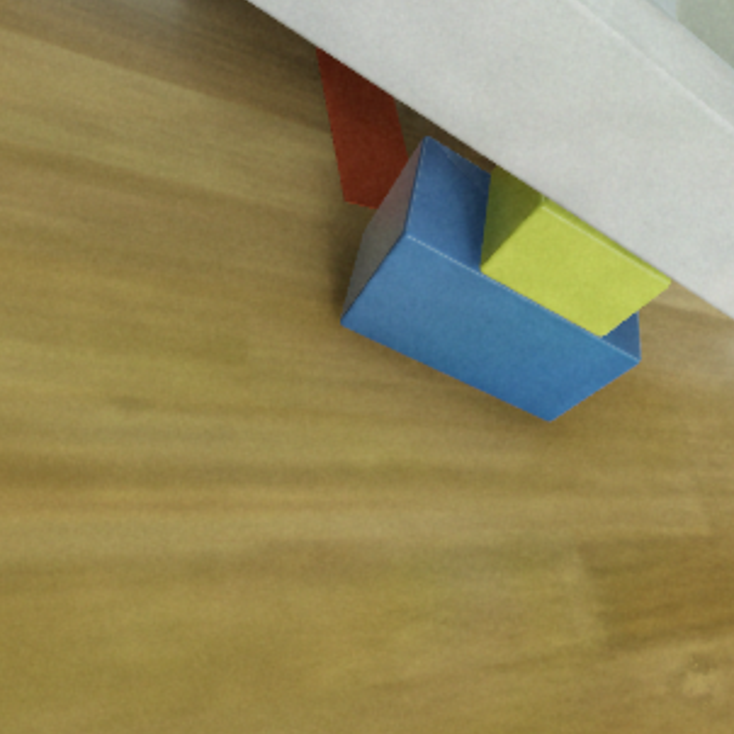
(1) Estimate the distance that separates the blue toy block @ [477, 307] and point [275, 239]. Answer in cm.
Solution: I'd say 5.0 centimetres.
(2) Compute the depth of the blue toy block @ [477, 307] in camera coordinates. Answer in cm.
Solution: Looks like 13.2 centimetres.
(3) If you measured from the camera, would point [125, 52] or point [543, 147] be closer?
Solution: Point [543, 147] is the nearer one.
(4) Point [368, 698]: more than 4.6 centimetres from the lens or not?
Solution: Yes.
